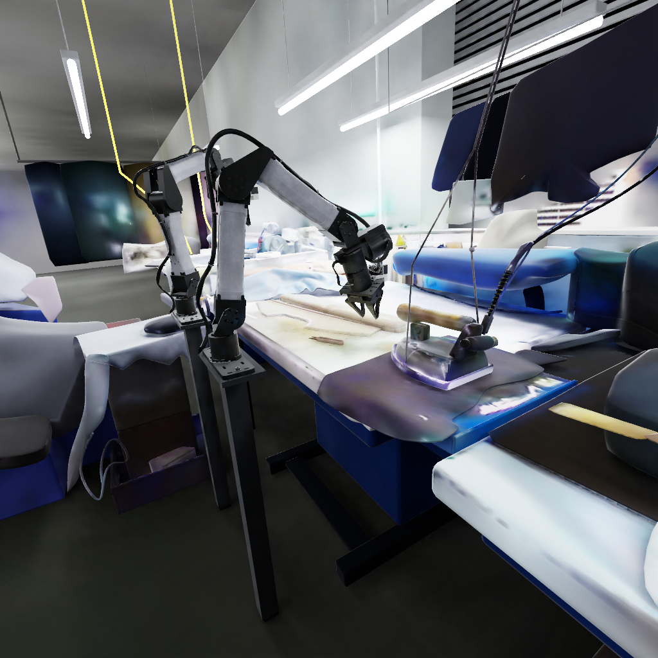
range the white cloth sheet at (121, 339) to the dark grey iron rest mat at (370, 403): 127.9 centimeters.
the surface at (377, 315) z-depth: 97.0 centimeters.
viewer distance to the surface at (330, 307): 121.0 centimeters.
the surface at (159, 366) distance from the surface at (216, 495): 58.2 centimeters.
